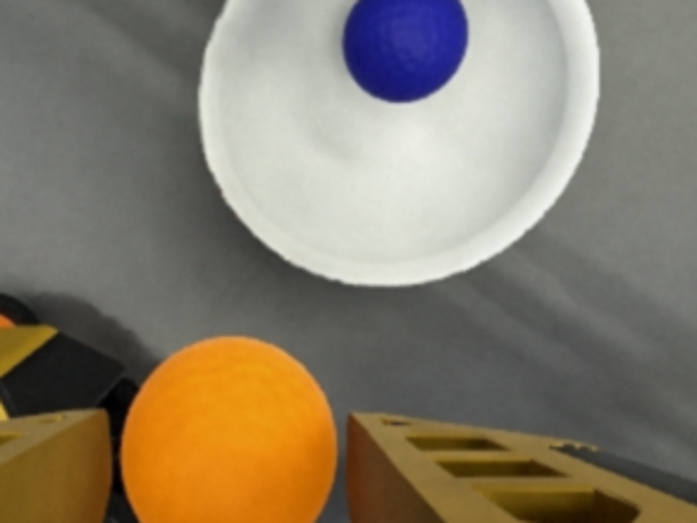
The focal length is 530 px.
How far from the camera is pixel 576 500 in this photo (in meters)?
0.05

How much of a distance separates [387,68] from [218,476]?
122 millimetres

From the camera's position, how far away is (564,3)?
14.6 centimetres

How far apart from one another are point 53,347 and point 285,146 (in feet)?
0.42

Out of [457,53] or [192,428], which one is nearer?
[192,428]

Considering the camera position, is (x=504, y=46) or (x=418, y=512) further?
(x=504, y=46)

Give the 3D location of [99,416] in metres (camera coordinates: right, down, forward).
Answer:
(-0.041, 0.024, 0.081)

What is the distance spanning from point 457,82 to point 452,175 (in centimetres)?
3.3

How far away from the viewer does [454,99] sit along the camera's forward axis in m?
0.20

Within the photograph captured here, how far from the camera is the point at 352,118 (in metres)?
0.20

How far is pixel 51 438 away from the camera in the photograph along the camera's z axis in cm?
6.2

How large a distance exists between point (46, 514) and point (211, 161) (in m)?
0.12

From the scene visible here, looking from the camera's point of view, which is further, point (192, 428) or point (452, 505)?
point (192, 428)

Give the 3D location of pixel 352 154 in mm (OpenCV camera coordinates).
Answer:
(-2, -44, 206)

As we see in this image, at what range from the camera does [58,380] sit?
0.20 metres

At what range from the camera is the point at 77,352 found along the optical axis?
8.48 inches

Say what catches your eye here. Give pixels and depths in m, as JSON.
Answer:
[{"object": "orange golf ball", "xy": [232, 445], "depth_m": 0.079}, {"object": "blue golf ball", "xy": [395, 37], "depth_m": 0.151}]

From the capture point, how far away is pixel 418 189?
0.20 meters
